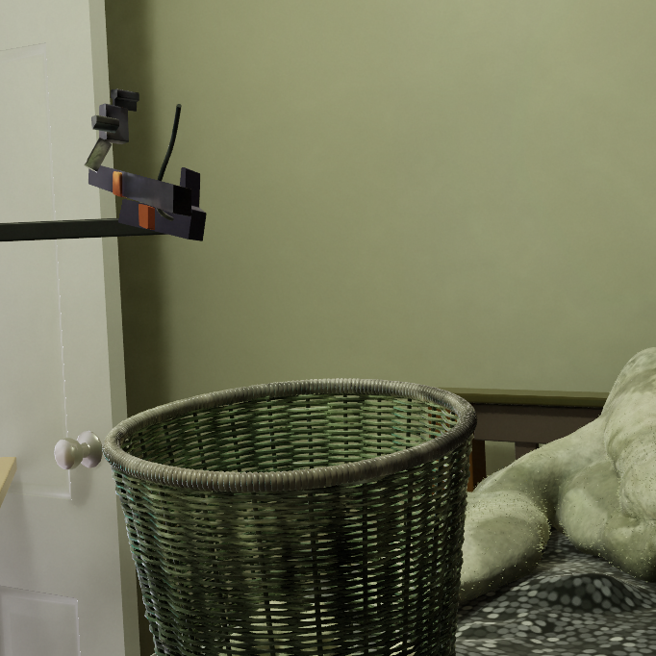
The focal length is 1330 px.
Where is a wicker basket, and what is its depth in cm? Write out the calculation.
Pixel: (163, 618)
Edge pixels: (125, 517), (466, 517)
Size in the image = 466 - 125 = 341 px
Real size ≈ 23.2 cm
Distance from the camera = focal length × real size / size in the image = 1330 × 23.2 / 341 = 90.5 cm
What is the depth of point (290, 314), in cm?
236.2
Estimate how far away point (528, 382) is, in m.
2.099
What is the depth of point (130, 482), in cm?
88.5
